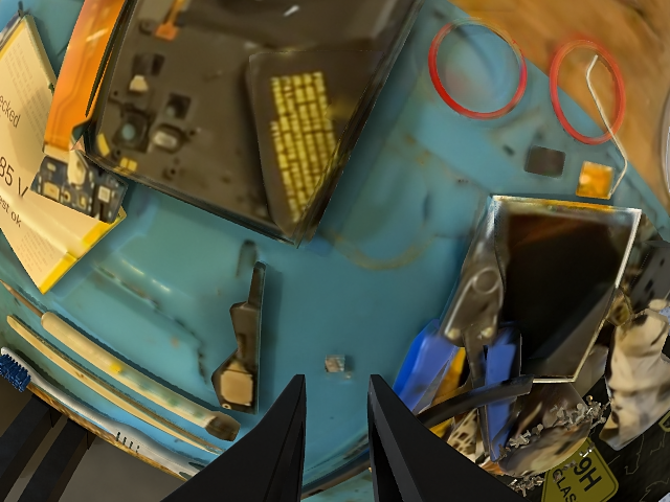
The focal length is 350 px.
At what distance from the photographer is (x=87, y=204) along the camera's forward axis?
9.3 centimetres

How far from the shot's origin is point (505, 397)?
0.108 m

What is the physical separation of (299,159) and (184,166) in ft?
0.112

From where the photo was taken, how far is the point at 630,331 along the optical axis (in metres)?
0.104

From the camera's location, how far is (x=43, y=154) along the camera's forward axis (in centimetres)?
8.8

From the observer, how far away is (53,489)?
357 mm

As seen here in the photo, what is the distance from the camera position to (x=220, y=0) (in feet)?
0.246

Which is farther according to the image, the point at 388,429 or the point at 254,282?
the point at 254,282

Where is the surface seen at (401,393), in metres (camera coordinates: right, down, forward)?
(0.025, 0.053, 0.120)

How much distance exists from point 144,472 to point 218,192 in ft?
6.624

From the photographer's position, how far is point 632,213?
86 mm

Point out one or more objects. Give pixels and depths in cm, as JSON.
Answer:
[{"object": "small dark square chip", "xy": [550, 163], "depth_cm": 9.4}, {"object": "black curved strip", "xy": [468, 398], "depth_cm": 10.8}, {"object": "blue handled pliers", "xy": [477, 303], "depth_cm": 10.2}, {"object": "crumpled beige cloth", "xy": [642, 364], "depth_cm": 9.9}]

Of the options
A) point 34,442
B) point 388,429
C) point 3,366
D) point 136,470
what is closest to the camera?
point 388,429

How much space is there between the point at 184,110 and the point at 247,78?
0.020 meters

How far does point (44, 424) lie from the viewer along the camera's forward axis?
46.2 centimetres

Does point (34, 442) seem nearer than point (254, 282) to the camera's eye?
No

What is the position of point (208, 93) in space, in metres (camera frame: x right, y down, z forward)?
(-0.035, -0.043, 0.085)

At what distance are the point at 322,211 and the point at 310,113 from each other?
28 millimetres
